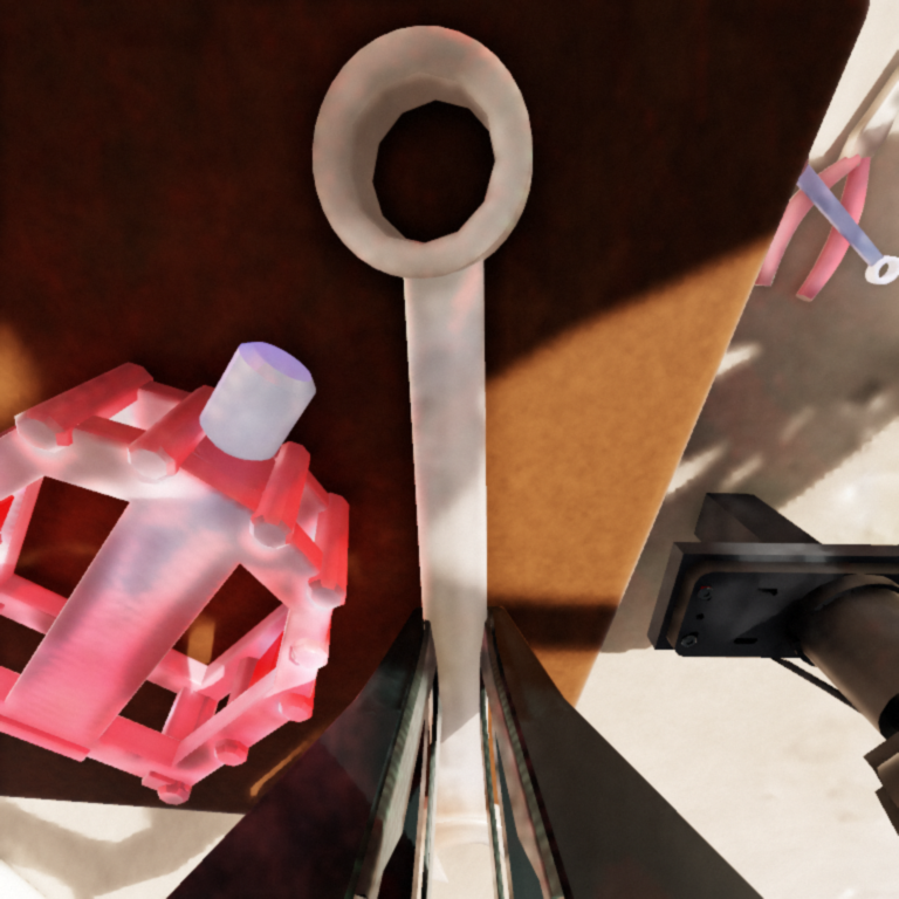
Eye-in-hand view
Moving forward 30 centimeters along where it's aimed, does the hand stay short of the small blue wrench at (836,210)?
No
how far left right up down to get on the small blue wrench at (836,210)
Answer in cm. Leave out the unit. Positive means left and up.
[-24.6, 11.7]
